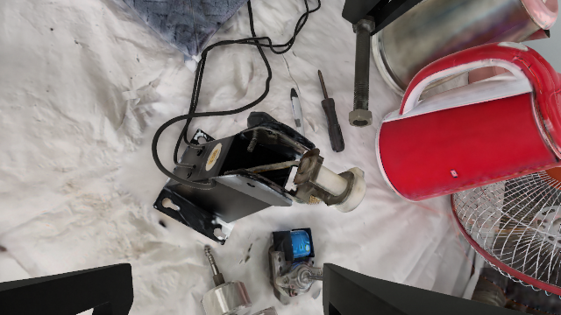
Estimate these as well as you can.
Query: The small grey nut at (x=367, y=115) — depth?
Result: 17.3 cm.
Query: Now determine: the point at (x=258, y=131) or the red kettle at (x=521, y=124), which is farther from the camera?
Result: The red kettle at (x=521, y=124).
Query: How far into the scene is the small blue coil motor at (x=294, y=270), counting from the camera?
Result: 41.5 cm.
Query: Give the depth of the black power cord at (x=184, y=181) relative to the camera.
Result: 33.0 cm.
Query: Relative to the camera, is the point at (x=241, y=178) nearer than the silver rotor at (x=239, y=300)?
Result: Yes.
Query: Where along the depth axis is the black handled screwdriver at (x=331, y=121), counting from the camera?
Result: 53.0 cm.
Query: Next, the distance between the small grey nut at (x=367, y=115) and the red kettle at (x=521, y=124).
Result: 36.1 cm.
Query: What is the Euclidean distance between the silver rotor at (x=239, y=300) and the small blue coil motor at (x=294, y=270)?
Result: 8.8 cm.
